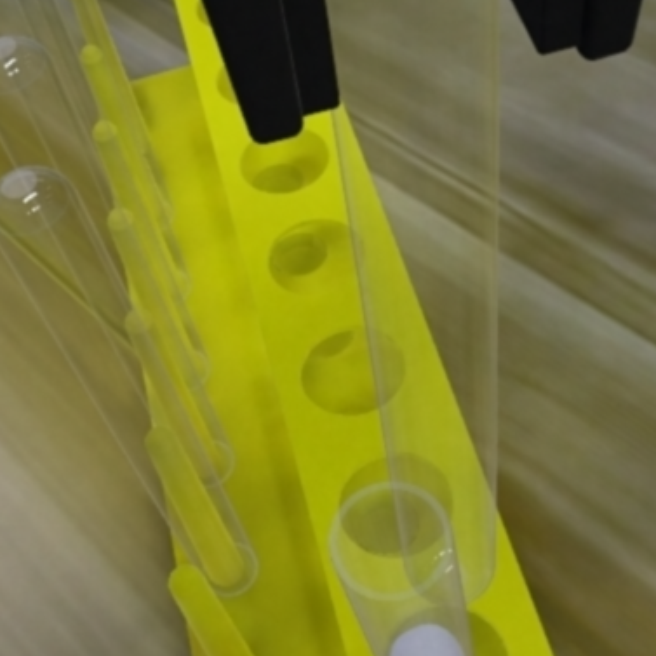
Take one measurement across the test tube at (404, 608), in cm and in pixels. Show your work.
Physical span ≈ 1.5 cm
Opposite edges: (356, 617), (464, 598)
Apparent span = √((464 − 356)² + (617 − 598)²) = 110 px
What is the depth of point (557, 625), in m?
0.283
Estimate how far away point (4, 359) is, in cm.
36.3
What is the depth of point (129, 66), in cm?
44.0
